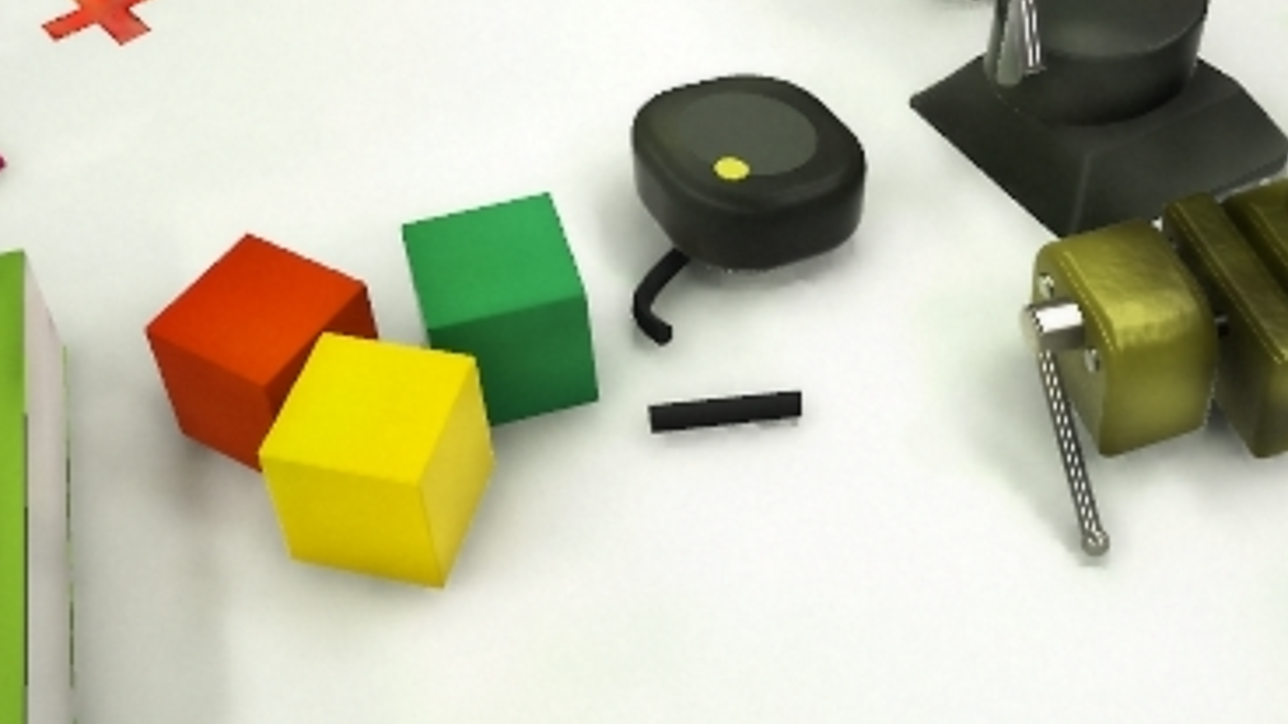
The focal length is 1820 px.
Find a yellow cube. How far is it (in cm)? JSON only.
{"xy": [418, 452], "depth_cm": 51.2}
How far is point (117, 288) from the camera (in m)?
0.649
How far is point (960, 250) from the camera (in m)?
0.621
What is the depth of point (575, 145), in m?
0.682
